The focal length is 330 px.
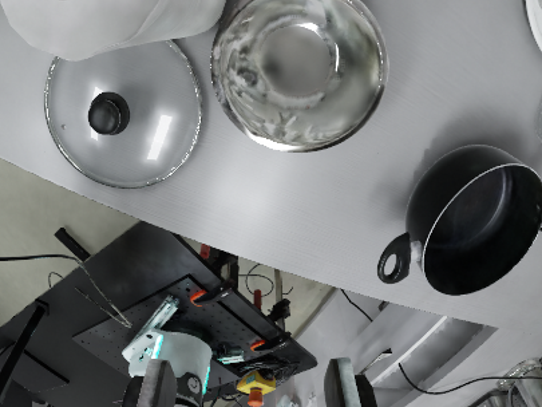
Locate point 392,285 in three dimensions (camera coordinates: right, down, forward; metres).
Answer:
(0.240, 0.163, 0.610)

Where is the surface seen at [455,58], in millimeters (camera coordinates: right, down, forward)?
(271, -206, 397)

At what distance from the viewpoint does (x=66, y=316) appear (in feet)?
2.295

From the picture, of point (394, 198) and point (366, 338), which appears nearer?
point (394, 198)

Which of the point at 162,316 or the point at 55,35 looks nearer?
the point at 55,35

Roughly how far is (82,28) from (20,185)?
183.6 centimetres

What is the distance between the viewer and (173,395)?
0.106 m

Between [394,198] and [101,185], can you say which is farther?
[394,198]

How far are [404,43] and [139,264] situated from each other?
0.596 metres

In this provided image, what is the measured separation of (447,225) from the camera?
1.777ft

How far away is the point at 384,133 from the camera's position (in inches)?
17.82

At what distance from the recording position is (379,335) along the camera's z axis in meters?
0.955

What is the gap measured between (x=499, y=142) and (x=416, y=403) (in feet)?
3.080

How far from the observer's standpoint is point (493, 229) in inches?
21.27

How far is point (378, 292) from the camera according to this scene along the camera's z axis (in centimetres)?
61.6

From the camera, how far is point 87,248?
1.664 meters

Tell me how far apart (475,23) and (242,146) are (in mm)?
396
